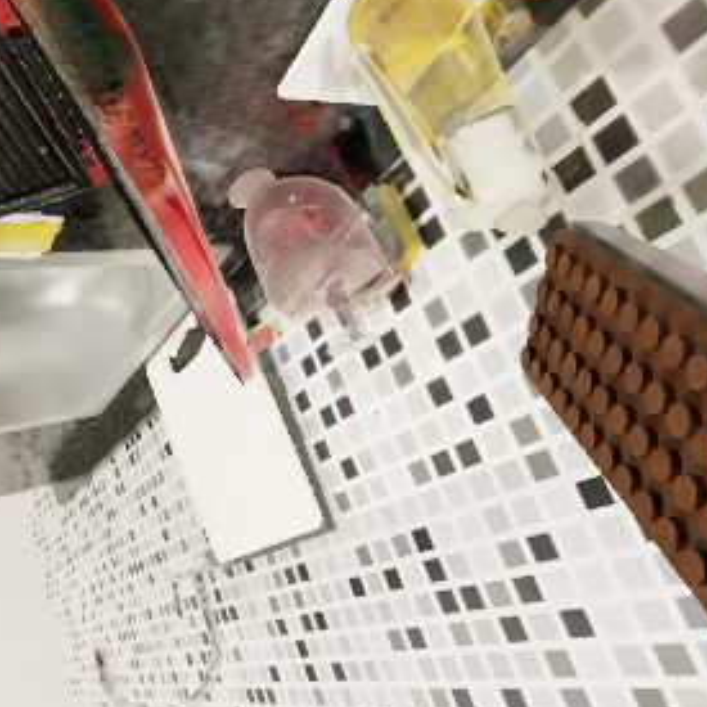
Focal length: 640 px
Operator: How far off is the beige cutting board located at (242,456) from whoever took this picture?
A: 32.4 in
B: 56.3 in
Robot: A
Operator: What depth would a depth sensor at the camera report for the surface at (98,302)?
A: 108.2 in
B: 75.9 in
C: 37.3 in
D: 53.2 in
Robot: C
Operator: Which is the more faraway one, the surface at (230,548) or the surface at (129,39)?
A: the surface at (129,39)
B: the surface at (230,548)
Robot: B
Operator: Give the depth of the surface at (695,572) relative to the camera.
A: 1.6 in
B: 1.1 in
C: 2.3 in
Robot: C
Operator: The surface at (302,170) — depth?
A: 25.6 in
B: 14.2 in
C: 46.0 in
D: 7.9 in
Robot: A
